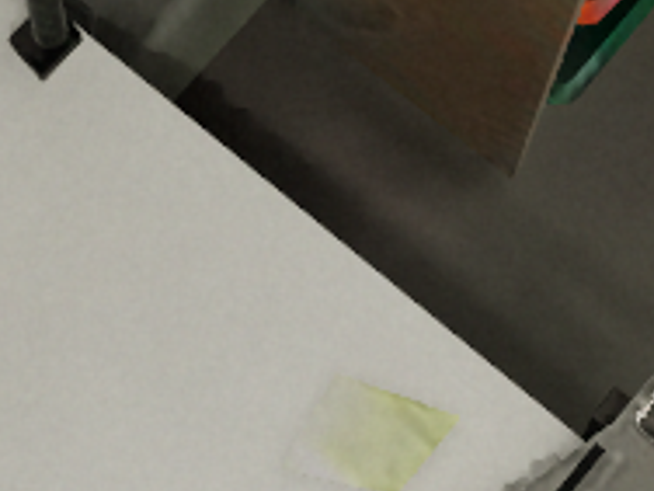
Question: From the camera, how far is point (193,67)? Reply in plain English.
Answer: Point (193,67) lies at roughly 2.18 metres from the camera.

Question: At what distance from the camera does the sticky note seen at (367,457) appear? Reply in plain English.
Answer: The scene depth at the sticky note seen at (367,457) is 1.43 metres.

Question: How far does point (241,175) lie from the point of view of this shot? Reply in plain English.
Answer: Point (241,175) has a depth from the camera of 1.49 metres.

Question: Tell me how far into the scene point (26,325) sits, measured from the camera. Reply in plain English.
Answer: Measured from the camera, point (26,325) is 1.45 metres away.

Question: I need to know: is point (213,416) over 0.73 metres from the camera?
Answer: yes

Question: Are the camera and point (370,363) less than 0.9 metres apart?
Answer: no

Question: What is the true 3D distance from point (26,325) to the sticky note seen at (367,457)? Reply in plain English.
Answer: In the real scene, point (26,325) and the sticky note seen at (367,457) are separated by 0.25 metres, point to point.

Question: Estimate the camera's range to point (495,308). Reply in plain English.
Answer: The distance from the camera to point (495,308) is 2.14 metres.

